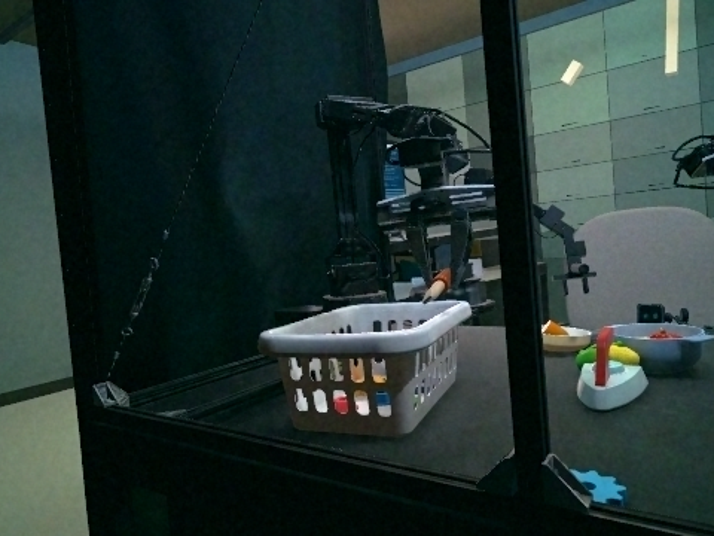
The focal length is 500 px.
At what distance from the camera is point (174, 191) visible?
0.820m

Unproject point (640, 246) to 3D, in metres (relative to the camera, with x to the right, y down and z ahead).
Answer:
(0.866, -0.066, 1.493)

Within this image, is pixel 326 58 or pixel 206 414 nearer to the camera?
pixel 206 414

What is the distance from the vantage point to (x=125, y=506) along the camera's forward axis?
0.678 metres

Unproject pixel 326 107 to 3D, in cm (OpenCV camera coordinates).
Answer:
(-5.3, -28.3, 88.5)

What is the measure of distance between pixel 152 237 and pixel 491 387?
55.6 cm

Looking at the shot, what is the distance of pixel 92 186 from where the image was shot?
0.725 metres

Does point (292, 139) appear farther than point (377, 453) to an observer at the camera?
Yes

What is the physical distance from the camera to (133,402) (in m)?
0.737

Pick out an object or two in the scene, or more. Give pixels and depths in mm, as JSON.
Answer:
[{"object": "white basket", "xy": [368, 344], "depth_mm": 493}]

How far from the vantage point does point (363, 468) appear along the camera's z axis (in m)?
0.422

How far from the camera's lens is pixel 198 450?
0.548 m

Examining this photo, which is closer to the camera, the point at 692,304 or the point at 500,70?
the point at 500,70

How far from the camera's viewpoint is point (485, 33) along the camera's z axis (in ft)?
1.086

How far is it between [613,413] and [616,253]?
3.765 ft

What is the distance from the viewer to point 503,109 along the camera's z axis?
0.334 m

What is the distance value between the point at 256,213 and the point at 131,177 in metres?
0.348

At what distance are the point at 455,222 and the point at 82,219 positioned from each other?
0.497 meters
